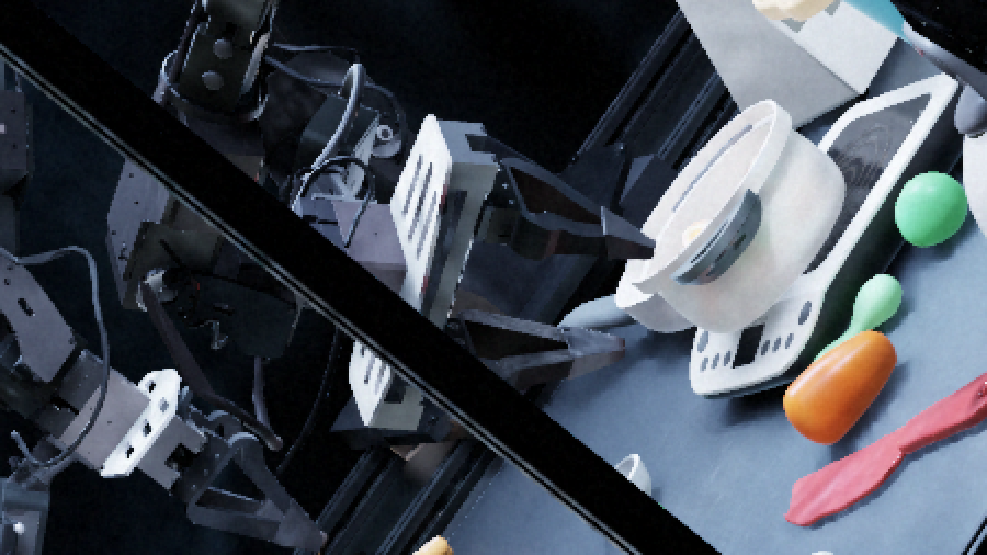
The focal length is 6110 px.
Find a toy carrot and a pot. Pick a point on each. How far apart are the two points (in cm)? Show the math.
Toy carrot: at (821, 395), depth ≈ 288.8 cm
Pot: at (753, 213), depth ≈ 299.2 cm
Offset in the image plane ≈ 8.8 cm
Depth offset = 299.2 - 288.8 = 10.4 cm
Total distance = √(offset in the image plane² + depth offset²) = √(8.8² + 10.4²) = 13.6 cm
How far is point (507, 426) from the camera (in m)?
2.33
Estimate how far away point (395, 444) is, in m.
3.47
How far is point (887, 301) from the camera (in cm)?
295.7
